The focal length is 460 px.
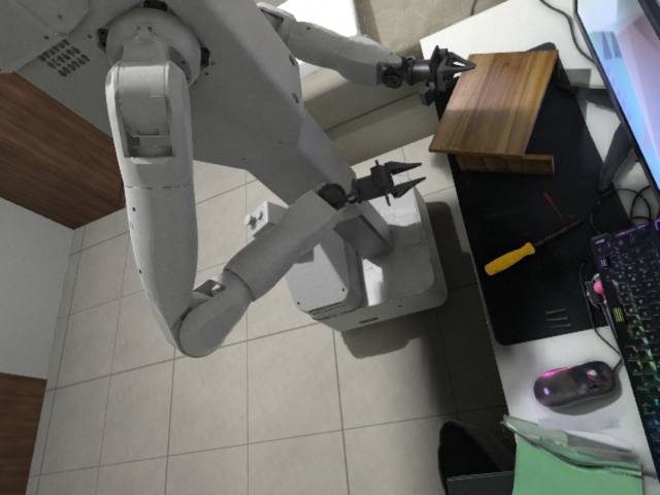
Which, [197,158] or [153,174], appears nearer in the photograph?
[153,174]

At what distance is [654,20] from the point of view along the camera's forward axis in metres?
0.63

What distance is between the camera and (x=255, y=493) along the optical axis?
1850 mm

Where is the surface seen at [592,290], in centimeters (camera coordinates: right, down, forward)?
(49.3, 8.0, 86.2)

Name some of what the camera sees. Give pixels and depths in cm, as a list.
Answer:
- black gaming mouse (557,390): 82.7 cm
- brown wooden box (489,113): 103.3 cm
- black desk mat (529,217): 100.7 cm
- yellow screwdriver (506,263): 96.9 cm

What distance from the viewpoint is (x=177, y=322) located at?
84.6cm

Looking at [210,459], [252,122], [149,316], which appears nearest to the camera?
[252,122]

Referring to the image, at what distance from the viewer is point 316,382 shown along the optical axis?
191.3 cm

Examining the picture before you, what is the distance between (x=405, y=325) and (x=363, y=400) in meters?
0.34

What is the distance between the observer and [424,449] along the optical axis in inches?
63.87

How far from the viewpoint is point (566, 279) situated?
3.033 ft

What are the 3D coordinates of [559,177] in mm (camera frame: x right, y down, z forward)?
(505, -153, 1010)

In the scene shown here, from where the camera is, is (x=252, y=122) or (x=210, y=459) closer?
(x=252, y=122)

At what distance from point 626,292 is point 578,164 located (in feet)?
1.12

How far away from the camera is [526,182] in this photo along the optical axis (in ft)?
3.42

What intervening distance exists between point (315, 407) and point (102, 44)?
59.33 inches

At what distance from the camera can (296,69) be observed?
3.482ft

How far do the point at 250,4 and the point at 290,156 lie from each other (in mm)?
336
